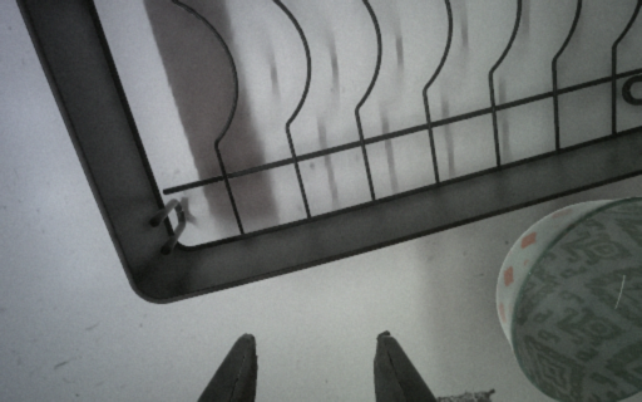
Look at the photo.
In camera coordinates, the black dish rack located at x=79, y=55 has a depth of 13 cm.
Between the spot at pixel x=152, y=388 and the spot at pixel x=400, y=364, the one closer to the camera is the spot at pixel x=400, y=364.
From the viewpoint of this photo, the spot at pixel x=553, y=302 is 24 cm away.
